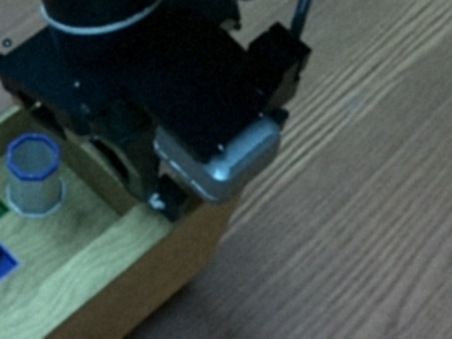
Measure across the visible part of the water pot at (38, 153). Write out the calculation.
True span ≈ 3.4 cm
Edge pixels: (8, 174), (59, 174)
Span in the image = 59 − 8 = 51 px
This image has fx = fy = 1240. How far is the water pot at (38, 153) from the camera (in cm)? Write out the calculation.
Distance = focal length × true span ÷ span in the image = 1240 × 3.4 ÷ 51 = 82.7 cm
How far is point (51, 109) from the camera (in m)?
0.55
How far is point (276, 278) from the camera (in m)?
0.84
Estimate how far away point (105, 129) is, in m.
0.55
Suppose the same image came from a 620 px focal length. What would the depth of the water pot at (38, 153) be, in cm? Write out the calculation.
Distance = focal length × true span ÷ span in the image = 620 × 3.4 ÷ 51 = 41.3 cm
